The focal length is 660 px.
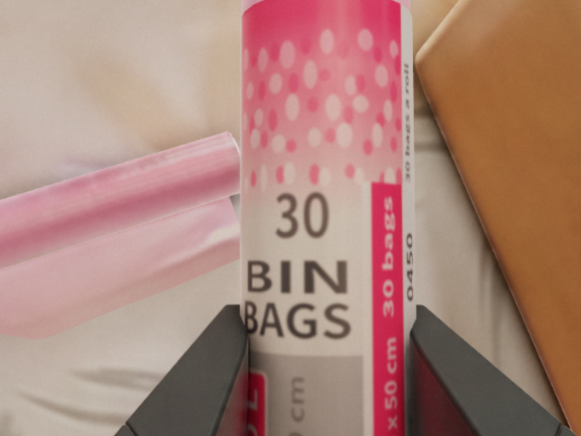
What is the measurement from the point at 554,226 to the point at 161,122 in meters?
0.16

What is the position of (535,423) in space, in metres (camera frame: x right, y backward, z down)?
(0.028, -0.076, 0.023)

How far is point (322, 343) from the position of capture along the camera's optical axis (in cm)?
9.1

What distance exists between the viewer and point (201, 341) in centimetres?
9.3

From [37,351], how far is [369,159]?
0.20m

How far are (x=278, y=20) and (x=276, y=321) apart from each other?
0.141 feet

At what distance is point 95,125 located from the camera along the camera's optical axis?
27.1cm

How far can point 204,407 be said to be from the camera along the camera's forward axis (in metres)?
0.08

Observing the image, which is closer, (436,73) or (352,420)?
(352,420)

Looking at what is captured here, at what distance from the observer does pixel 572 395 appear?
0.879 feet

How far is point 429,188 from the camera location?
0.29 m

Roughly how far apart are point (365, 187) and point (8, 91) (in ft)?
0.72

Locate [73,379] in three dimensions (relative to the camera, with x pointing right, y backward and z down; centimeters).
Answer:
(-8.3, -25.1, 6.2)

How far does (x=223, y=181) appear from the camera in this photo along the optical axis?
9.99 inches

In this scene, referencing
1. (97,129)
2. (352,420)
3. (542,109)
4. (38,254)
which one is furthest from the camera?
(97,129)

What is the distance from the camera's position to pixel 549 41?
0.683ft

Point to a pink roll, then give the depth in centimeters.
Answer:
(109, 240), 25.8 centimeters

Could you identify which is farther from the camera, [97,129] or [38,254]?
[97,129]
